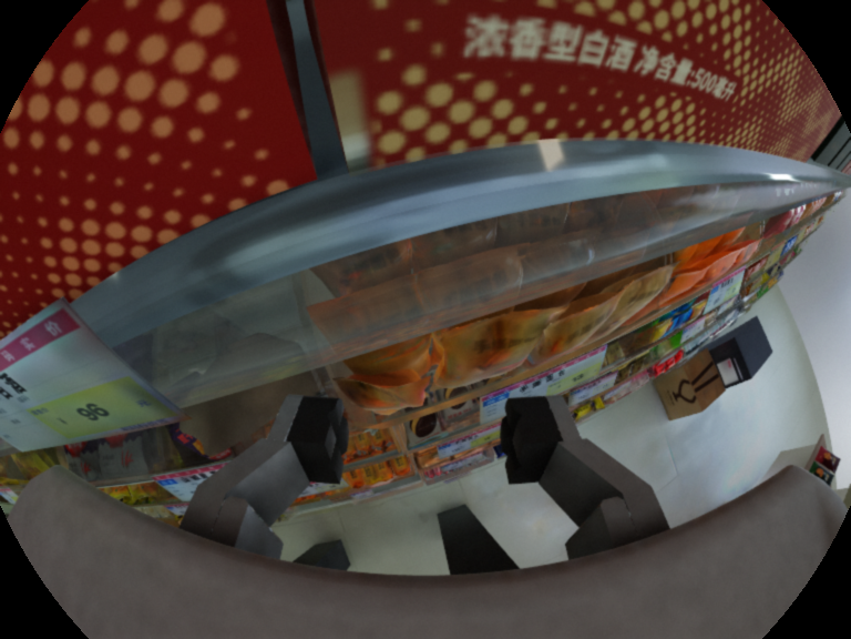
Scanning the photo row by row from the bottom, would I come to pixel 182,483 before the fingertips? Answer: yes
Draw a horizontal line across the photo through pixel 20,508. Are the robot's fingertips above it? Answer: yes
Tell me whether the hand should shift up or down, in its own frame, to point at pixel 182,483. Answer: down
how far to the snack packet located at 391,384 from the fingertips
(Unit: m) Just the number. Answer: 0.074
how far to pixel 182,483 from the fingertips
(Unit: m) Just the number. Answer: 0.213
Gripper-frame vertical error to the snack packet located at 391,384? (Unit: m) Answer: down by 0.043
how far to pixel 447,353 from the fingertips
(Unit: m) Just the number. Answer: 0.084
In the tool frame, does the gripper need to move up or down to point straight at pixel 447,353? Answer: down
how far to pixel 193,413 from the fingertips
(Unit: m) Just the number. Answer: 0.295
